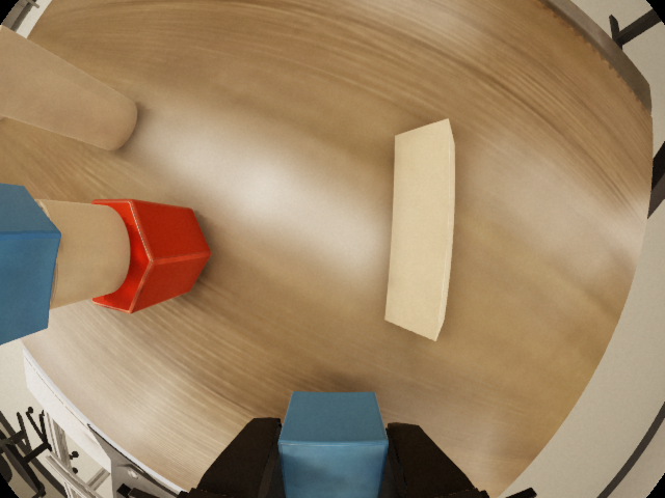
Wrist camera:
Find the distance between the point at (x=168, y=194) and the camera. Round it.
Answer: around 11 cm
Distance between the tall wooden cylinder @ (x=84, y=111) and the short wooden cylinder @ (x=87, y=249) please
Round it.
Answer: around 7 cm
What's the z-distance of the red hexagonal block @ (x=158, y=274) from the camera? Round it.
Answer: around 8 cm
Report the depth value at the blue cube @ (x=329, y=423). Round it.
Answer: around 7 cm
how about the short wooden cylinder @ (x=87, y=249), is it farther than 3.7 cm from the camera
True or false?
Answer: true
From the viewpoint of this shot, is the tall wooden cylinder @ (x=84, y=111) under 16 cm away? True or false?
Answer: true
